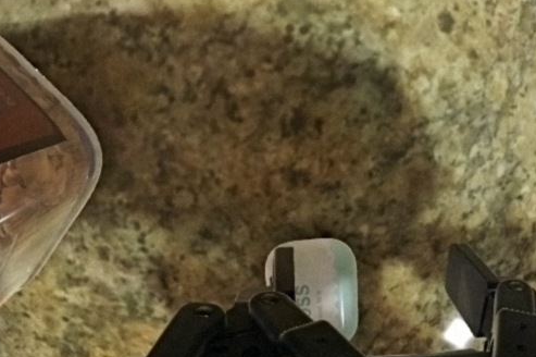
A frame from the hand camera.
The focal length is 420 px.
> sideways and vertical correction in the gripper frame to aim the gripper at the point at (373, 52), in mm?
6 to the right, 84 up
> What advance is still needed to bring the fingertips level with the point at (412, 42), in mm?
46
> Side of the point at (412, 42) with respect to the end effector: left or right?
right
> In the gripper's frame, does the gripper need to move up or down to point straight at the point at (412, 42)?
up
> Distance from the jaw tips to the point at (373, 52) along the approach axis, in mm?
46
